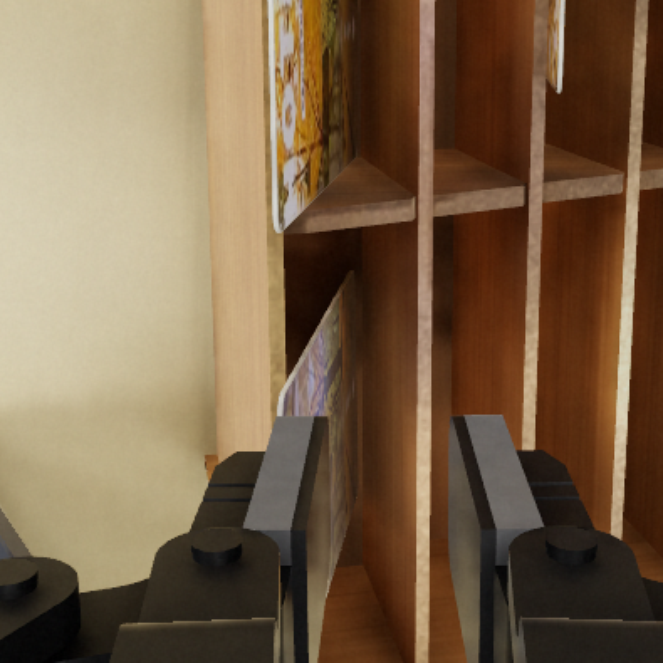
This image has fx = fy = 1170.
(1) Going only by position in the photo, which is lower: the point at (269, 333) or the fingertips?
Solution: the fingertips
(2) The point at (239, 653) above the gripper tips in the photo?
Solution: no
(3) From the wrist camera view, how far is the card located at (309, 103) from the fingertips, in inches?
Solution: 2.9
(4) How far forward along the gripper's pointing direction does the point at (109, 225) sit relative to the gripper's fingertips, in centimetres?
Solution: 17.9
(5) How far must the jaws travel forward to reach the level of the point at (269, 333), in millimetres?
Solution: 40
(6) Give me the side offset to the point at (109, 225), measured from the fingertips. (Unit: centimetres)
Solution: left 7.6
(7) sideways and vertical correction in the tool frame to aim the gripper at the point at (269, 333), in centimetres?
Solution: left 1.9, then up 1.1
